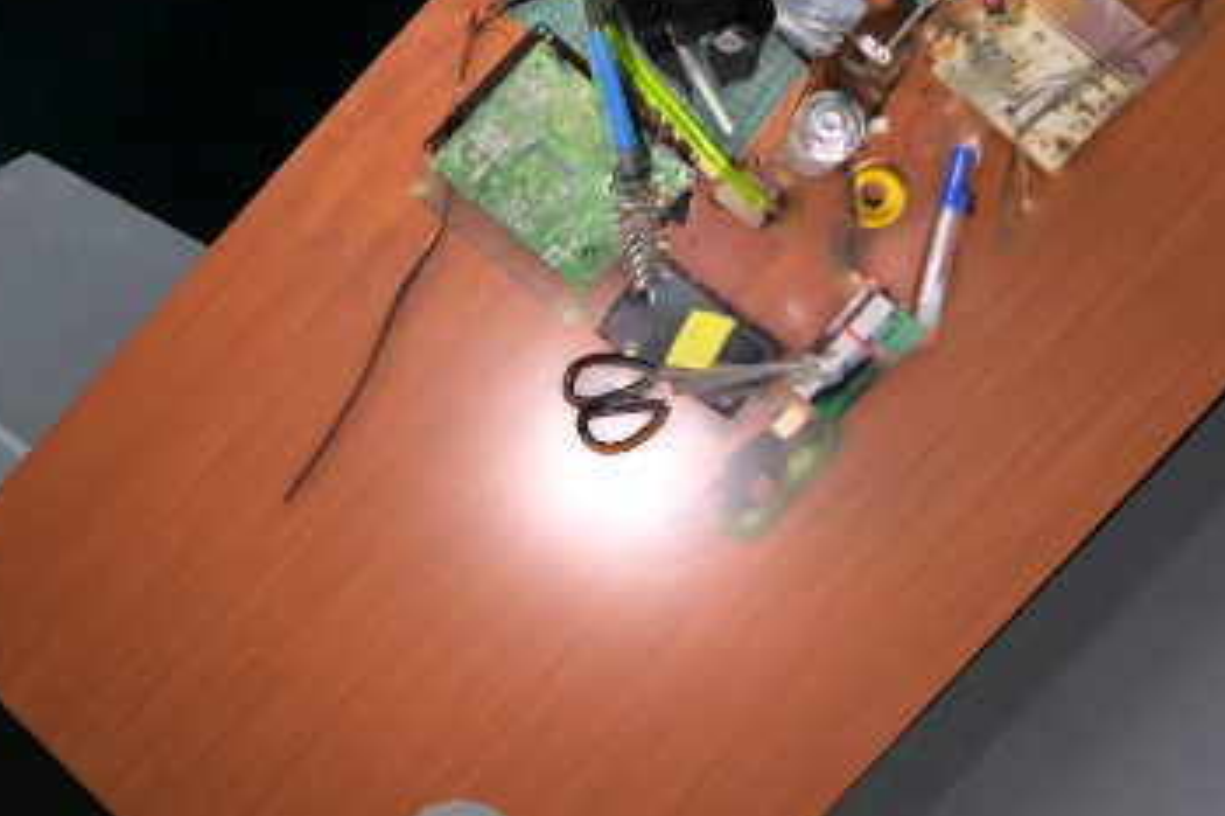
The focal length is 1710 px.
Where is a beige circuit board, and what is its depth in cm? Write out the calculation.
Pixel: (999, 64)
Edges: (969, 26), (1091, 129)
Size in pixels = √((1091 − 969)² + (129 − 26)²) = 160 px
Physical size ≈ 11.6 cm
Depth = focal length × physical size ÷ size in pixels = 1710 × 11.6 ÷ 160 = 124.0 cm
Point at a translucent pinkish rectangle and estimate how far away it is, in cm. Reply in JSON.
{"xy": [1093, 8], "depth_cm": 124.6}
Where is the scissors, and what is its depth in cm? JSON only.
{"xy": [617, 397], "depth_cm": 126.8}
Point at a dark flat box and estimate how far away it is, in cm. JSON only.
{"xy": [645, 309], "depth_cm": 126.7}
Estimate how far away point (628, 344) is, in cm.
126.8
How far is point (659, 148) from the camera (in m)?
1.256
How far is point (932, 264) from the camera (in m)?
1.244
